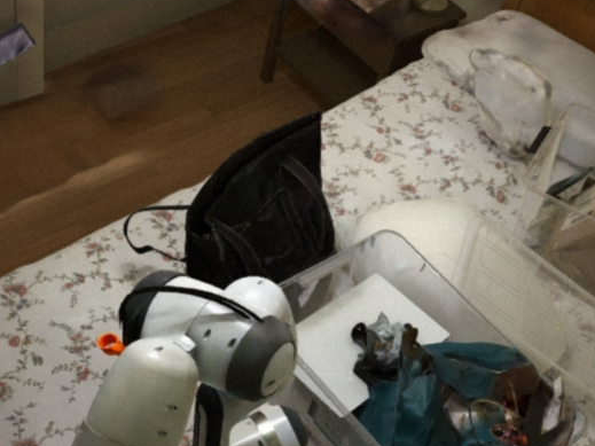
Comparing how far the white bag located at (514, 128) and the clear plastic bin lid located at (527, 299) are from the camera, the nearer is the clear plastic bin lid.
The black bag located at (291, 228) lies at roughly 1.99 m from the camera.
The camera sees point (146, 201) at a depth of 3.21 m.
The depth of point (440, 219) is 2.06 m.
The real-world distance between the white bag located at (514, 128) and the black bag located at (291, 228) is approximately 0.72 m.
